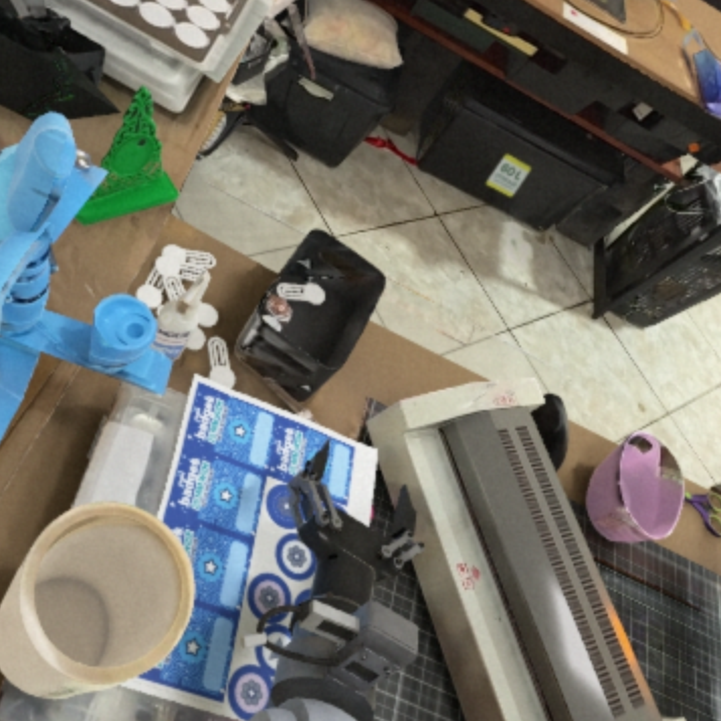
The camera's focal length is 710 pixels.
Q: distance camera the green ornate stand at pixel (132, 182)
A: 797 millimetres.
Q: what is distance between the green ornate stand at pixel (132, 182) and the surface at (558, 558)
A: 627 millimetres.
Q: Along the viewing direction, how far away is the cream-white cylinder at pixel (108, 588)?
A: 547 millimetres.
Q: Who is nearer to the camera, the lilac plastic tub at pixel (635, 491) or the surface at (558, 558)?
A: The surface at (558, 558).
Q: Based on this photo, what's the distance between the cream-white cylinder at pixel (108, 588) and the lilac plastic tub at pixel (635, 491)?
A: 752 millimetres.
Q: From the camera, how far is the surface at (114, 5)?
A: 899 millimetres.
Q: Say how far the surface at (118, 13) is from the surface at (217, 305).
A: 420 millimetres.
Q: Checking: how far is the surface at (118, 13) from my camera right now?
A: 898 millimetres.
